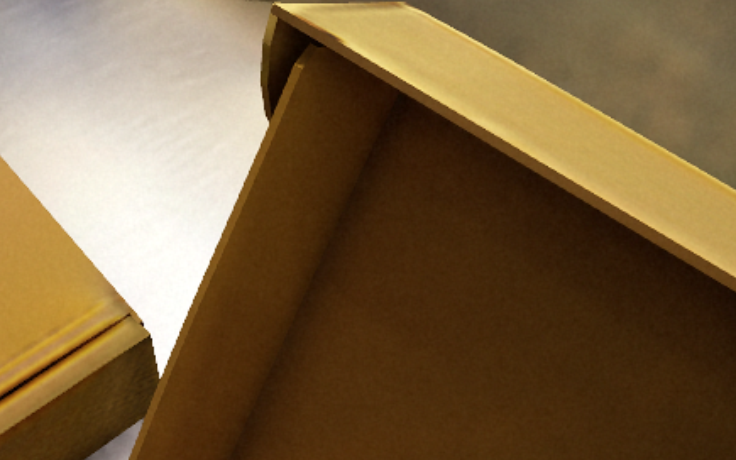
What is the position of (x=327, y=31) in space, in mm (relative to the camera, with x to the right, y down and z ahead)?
(-6, -28, 132)

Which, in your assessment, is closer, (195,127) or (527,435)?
(527,435)

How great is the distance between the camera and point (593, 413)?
0.167m

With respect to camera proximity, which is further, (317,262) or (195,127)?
(195,127)

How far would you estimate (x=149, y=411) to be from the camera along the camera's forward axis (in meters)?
0.165

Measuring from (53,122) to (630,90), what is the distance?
0.223m

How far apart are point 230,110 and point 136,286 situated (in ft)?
0.276

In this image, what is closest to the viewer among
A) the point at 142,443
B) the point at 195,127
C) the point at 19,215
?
the point at 142,443

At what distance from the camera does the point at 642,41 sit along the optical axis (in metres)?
0.391

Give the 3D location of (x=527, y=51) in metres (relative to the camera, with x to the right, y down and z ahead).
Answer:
(0.065, -0.073, 0.382)

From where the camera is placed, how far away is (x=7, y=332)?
24.2 centimetres

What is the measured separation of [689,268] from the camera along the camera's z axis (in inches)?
6.03

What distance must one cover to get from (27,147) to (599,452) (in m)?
0.243

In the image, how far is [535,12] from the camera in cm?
39.8

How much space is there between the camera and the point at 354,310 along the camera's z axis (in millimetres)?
187

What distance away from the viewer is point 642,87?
0.374m

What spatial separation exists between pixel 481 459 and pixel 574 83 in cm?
22.7

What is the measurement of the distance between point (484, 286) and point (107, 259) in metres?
0.172

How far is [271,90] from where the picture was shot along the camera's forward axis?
0.477ft

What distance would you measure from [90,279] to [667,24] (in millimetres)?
269

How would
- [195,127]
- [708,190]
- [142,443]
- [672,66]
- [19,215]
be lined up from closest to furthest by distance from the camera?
[708,190]
[142,443]
[19,215]
[195,127]
[672,66]

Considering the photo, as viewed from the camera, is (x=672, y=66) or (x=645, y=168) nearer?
(x=645, y=168)

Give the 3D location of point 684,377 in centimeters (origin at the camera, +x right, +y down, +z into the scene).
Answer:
(5.3, 2.5, 15.7)
